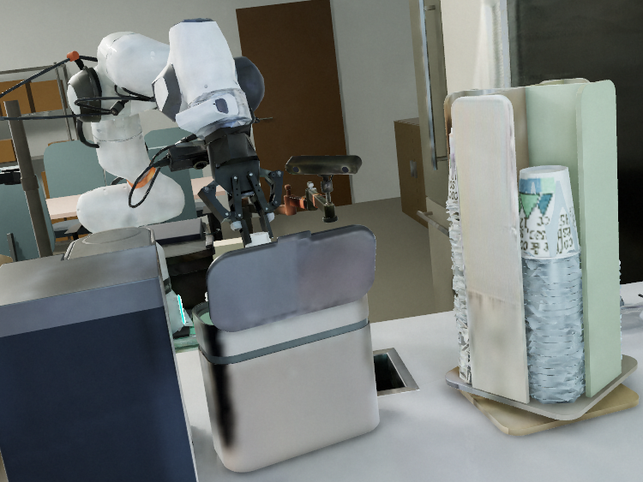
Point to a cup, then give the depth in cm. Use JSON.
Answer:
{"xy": [532, 241], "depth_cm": 92.3}

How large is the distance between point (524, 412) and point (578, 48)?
155.4 centimetres

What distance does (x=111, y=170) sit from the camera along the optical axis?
1589 millimetres

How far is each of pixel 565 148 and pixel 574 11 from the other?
142.6cm

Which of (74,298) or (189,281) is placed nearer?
(74,298)

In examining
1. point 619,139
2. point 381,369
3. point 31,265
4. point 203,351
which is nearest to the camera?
point 31,265

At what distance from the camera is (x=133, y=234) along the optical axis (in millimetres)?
997

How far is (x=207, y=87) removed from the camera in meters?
1.02

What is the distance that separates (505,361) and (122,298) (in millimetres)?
544

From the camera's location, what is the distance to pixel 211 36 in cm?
103.6

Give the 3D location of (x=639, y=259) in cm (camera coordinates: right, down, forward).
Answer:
(107.9, 6.4, 238.1)

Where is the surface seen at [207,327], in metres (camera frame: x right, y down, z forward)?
(-0.149, 0.113, 0.906)

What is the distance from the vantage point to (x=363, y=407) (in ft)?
3.30

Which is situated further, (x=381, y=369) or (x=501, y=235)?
(x=381, y=369)

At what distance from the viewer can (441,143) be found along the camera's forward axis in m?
2.79

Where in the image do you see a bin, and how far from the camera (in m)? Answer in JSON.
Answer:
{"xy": [294, 360], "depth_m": 0.947}

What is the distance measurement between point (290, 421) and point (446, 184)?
6.534ft

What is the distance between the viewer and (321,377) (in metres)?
0.97

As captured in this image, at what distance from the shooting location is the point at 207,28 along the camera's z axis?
1039 millimetres
